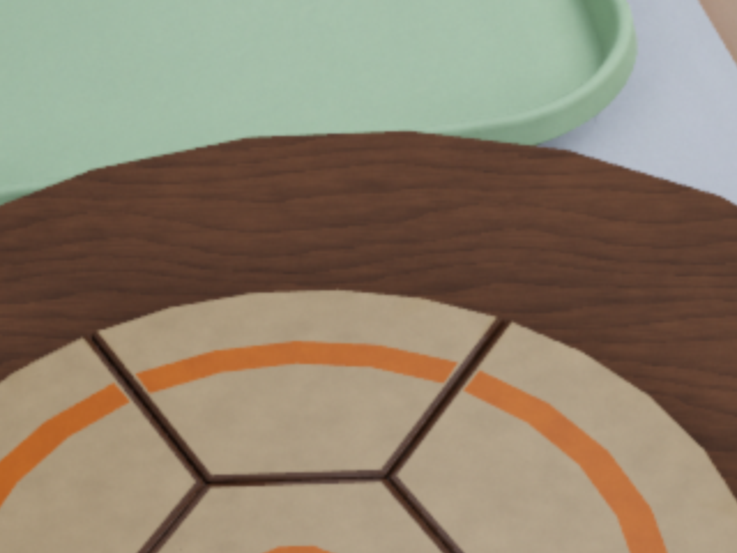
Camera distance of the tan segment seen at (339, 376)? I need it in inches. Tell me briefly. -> Depth: 15.1 inches.
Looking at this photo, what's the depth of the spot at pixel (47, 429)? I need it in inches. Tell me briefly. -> Roughly 14.8 inches from the viewpoint.
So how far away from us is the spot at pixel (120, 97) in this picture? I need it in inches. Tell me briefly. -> Roughly 21.6 inches.
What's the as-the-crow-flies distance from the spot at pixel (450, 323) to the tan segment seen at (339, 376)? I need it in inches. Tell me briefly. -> I get 0.8 inches.
